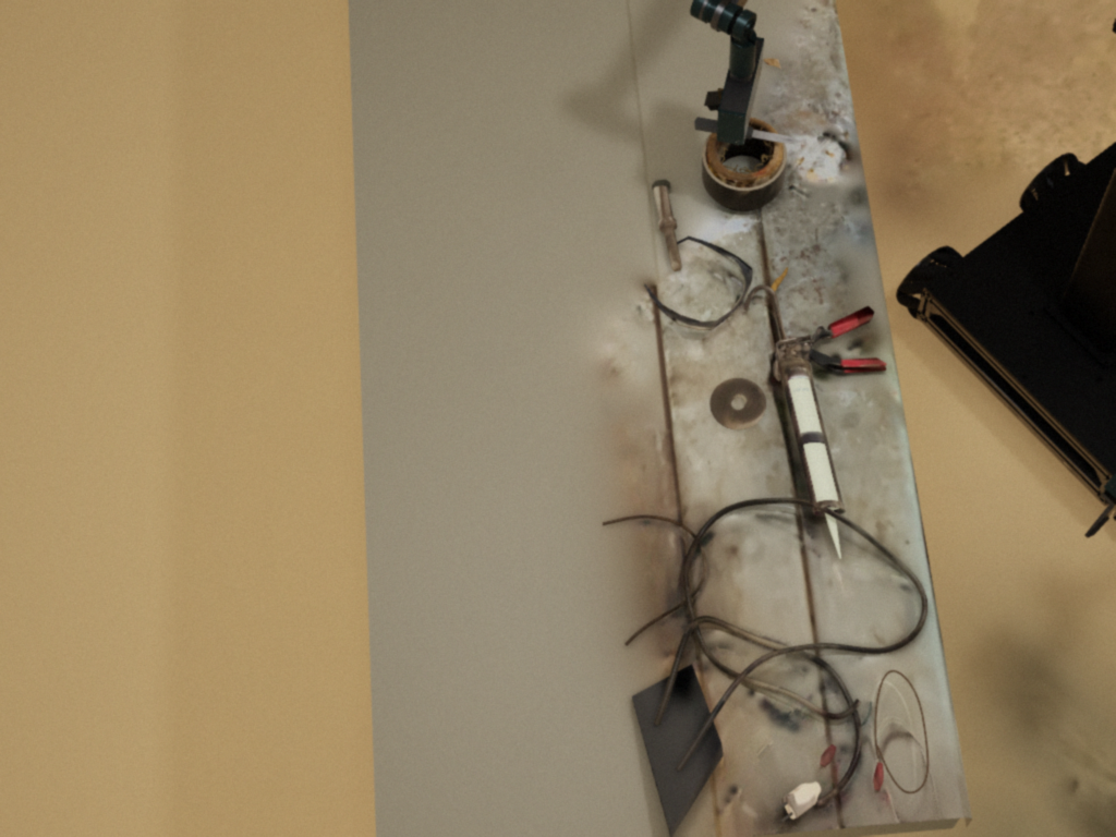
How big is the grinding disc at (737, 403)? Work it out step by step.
True size ~ 9.1 cm
Edge pixels: (709, 403), (766, 403)
Size in the image = 766 - 709 = 57 px
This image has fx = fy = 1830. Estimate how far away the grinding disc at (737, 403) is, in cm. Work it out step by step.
Depth = focal length * true size / size in the image = 1830 * 9.1 / 57 = 292.2 cm
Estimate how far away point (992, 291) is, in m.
3.66
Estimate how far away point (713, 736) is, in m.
2.71
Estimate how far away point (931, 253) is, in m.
3.81
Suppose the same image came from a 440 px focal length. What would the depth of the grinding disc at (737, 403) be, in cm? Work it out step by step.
Depth = focal length * true size / size in the image = 440 * 9.1 / 57 = 70.2 cm
